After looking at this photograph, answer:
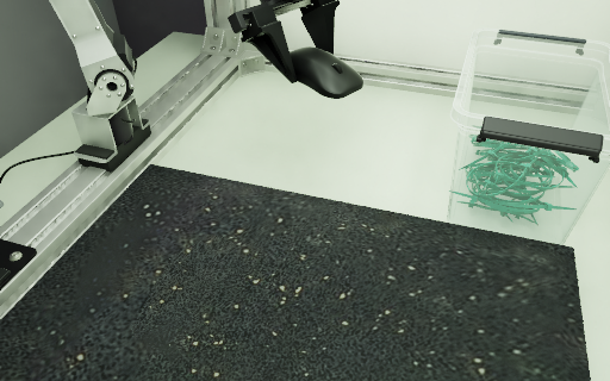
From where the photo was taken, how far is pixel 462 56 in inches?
36.57

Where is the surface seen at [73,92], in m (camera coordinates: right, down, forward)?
(-1.003, -0.425, 2.190)

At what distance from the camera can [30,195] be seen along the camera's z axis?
0.728m

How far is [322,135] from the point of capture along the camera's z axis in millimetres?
844

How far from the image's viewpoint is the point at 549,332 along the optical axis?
52.4cm

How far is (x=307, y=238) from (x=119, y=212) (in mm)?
257

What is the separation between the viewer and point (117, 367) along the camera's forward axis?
49.8cm

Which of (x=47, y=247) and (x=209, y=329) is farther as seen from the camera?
(x=47, y=247)

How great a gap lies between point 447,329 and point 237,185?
1.136 ft

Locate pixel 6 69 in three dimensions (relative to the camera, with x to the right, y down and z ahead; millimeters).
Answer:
(-1090, -441, 1847)

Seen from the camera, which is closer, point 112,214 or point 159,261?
point 159,261

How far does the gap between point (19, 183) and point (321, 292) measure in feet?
1.615

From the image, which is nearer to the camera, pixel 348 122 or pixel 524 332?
pixel 524 332

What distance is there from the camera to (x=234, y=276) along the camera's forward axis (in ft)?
1.928

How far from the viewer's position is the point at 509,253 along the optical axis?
613 mm

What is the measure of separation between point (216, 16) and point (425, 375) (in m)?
0.792

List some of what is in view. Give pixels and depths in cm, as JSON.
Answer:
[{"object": "transparent bin", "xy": [486, 177], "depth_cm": 59.6}, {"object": "computer mouse", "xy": [325, 64], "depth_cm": 62.8}]

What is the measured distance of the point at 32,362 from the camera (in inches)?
19.82
